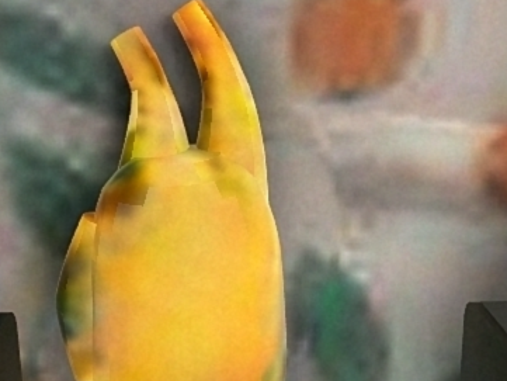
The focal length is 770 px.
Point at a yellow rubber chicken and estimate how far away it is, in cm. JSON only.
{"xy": [145, 300], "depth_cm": 14.3}
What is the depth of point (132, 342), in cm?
14.6
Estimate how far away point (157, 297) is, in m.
0.142
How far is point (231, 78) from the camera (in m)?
0.157
